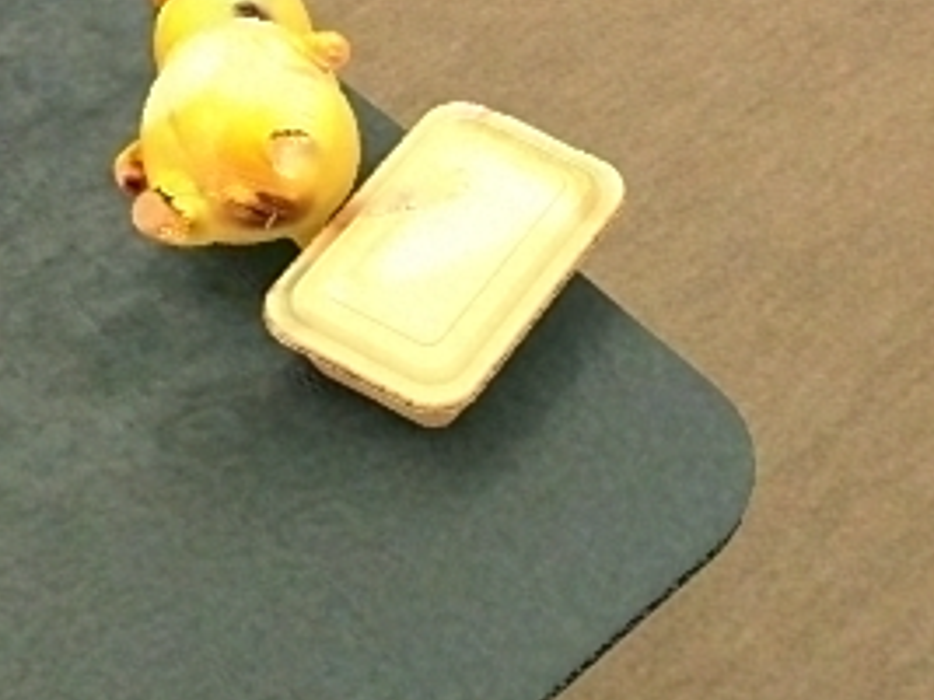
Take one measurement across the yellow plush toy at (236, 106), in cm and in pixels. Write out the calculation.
True size ≈ 11.6 cm
Edges: (150, 87), (356, 134)
Size in pixels = √((356 - 150)² + (134 - 87)²) = 211 px
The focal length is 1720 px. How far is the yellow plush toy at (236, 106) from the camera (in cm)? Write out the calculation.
Distance = focal length · true size / size in pixels = 1720 · 11.6 / 211 = 94.6 cm
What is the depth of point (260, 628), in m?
0.864
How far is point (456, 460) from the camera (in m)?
0.917
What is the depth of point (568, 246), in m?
0.923
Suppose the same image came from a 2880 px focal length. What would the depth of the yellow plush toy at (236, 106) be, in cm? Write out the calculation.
Distance = focal length · true size / size in pixels = 2880 · 11.6 / 211 = 158.3 cm
